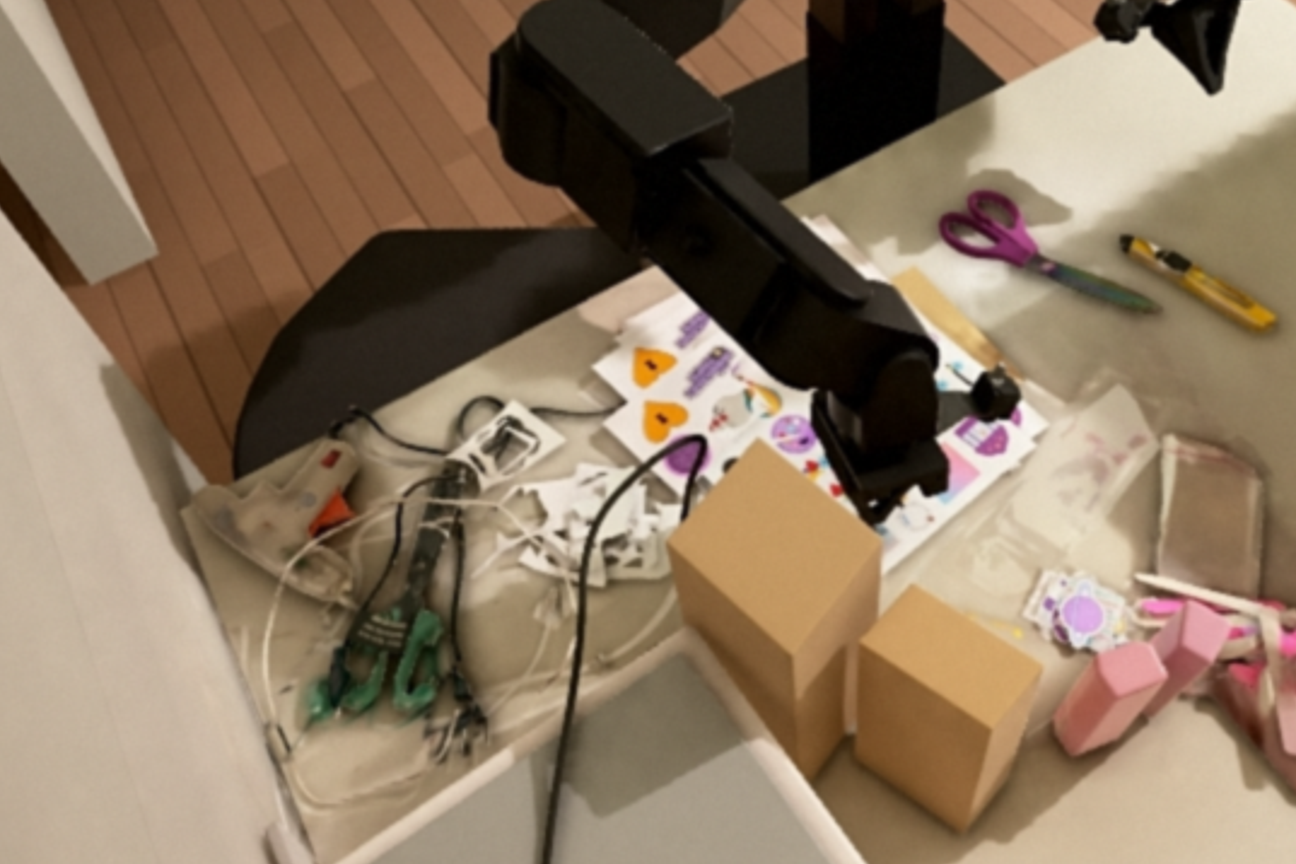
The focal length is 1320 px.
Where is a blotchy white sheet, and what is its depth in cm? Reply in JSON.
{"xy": [1063, 462], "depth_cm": 103.2}
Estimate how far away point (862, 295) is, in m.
0.81
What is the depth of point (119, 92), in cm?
244.2
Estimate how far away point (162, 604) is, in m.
0.84
